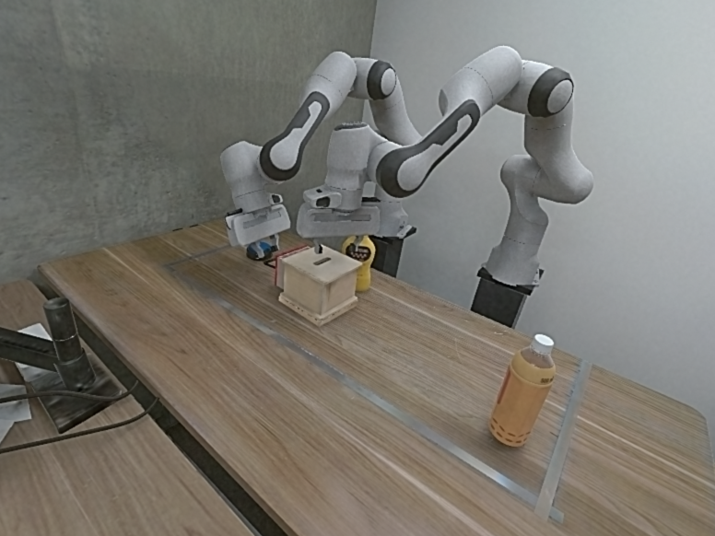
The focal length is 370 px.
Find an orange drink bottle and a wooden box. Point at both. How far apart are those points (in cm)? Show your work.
Orange drink bottle: at (509, 415), depth: about 60.9 cm
Wooden box: at (326, 284), depth: about 84.8 cm
Gap in the image plane: about 37.0 cm
Depth gap = 84.8 - 60.9 = 23.9 cm
Straight-line distance = sqrt(gap in the image plane^2 + depth gap^2) = sqrt(37.0^2 + 23.9^2) = 44.0 cm
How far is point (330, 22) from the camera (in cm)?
156.8
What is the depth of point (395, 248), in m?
1.489
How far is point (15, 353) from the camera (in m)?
0.642
